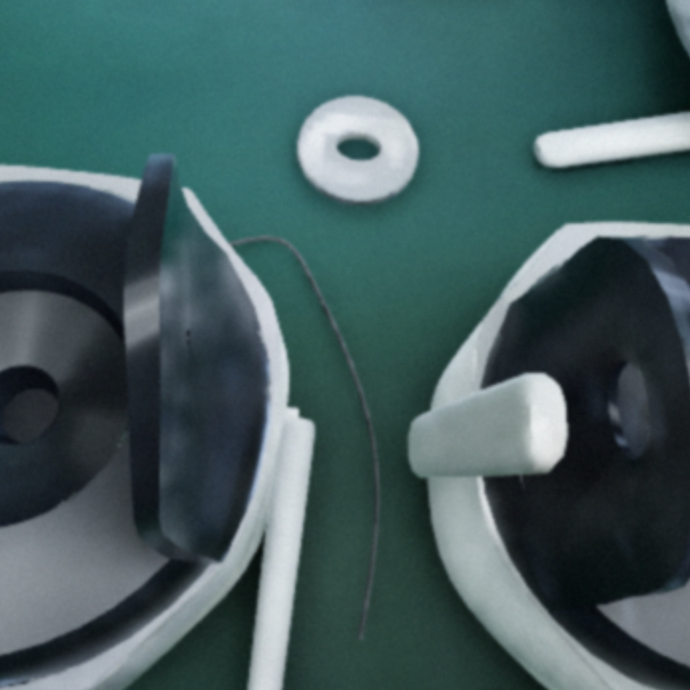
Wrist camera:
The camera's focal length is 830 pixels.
Query: What depth does the camera see the white ring at (x=351, y=180) at?
Result: 282 mm.
Query: Can you tell how much farther the camera is from pixel (x=74, y=12) than from pixel (x=649, y=256)?
Result: 157 mm.
Query: What's farther from the viewpoint: pixel (x=222, y=449) or pixel (x=166, y=367)?
Result: Pixel (x=222, y=449).
Query: How far away does pixel (x=445, y=36) sit from the point where this was shot?
Result: 308 mm.
